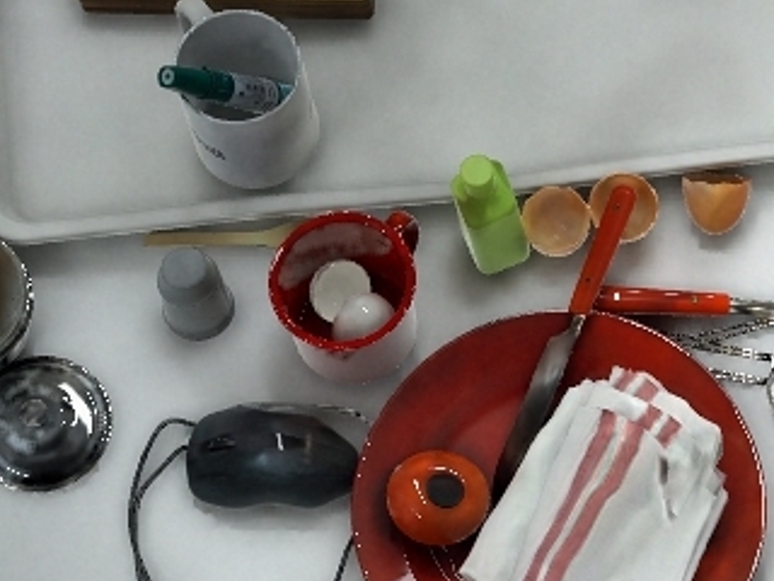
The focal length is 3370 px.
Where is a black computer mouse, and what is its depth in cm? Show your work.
Position in the image: (284, 456)
Edges: (186, 457), (359, 457)
Span in pixels = 359 − 186 = 173 px
Actual span ≈ 11.0 cm
Distance from the camera = focal length × actual span ÷ span in pixels = 3370 × 11.0 ÷ 173 = 214.3 cm
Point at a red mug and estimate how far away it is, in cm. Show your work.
Position in the image: (301, 267)
Edges: (344, 210), (344, 382)
Span in pixels = 382 − 210 = 172 px
Actual span ≈ 11.2 cm
Distance from the camera = focal length × actual span ÷ span in pixels = 3370 × 11.2 ÷ 172 = 219.4 cm
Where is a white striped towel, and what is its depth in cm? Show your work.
Position in the image: (579, 555)
Edges: (544, 479), (703, 551)
Span in pixels = √((703 − 544)² + (551 − 479)²) = 175 px
Actual span ≈ 10.7 cm
Distance from the camera = focal length × actual span ÷ span in pixels = 3370 × 10.7 ÷ 175 = 206.1 cm
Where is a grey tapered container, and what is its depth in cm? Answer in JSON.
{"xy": [194, 313], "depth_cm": 212.5}
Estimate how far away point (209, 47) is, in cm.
215.1
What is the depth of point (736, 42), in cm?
222.1
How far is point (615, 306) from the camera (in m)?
2.14
